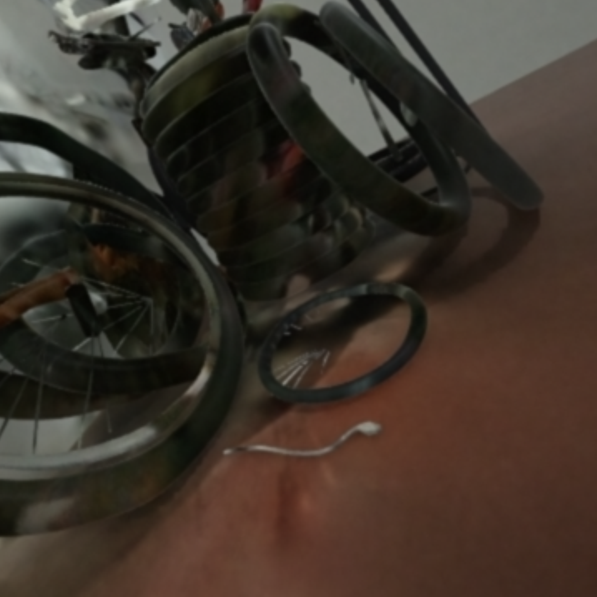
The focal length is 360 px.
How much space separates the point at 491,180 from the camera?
584 mm

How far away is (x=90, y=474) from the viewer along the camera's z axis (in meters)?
0.42

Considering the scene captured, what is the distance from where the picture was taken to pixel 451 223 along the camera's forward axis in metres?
0.72

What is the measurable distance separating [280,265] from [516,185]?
470 millimetres

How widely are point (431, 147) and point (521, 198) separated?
0.42 metres

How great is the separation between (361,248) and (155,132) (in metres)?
0.58

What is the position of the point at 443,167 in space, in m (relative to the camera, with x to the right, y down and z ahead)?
(0.345, -0.326, 0.940)

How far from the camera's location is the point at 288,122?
567mm

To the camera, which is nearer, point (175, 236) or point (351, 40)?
point (351, 40)

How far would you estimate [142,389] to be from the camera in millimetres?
610

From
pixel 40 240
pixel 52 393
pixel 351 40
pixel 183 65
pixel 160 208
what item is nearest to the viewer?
pixel 351 40

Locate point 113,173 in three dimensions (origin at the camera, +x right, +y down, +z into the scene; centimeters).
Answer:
(-54.0, -36.6, 96.0)

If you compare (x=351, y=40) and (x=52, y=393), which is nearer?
(x=351, y=40)

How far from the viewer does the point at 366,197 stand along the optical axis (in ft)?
1.99

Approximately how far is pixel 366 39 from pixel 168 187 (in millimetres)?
863

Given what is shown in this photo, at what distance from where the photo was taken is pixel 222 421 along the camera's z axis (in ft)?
1.89

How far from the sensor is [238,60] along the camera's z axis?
2.317 feet
